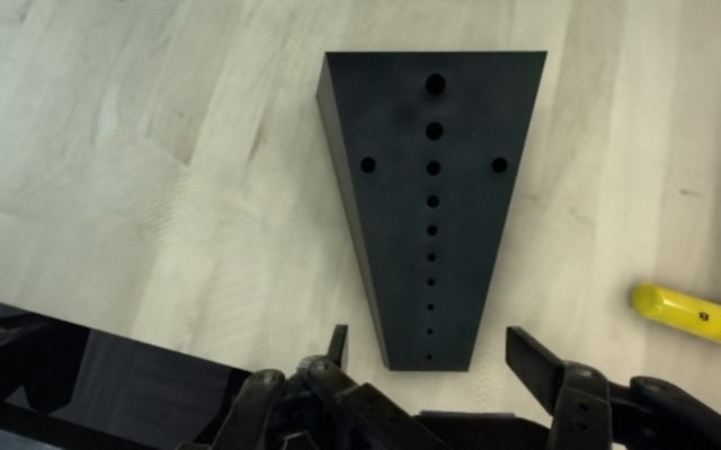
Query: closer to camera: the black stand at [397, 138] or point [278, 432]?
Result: Point [278, 432].
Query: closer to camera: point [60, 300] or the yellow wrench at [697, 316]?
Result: The yellow wrench at [697, 316].
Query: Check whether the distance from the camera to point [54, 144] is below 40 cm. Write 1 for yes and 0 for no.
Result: 1
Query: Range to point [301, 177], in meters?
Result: That's 0.190 m.
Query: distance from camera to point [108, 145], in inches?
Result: Somewhere near 7.7 in.
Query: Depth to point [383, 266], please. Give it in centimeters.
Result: 15.8 cm or so.
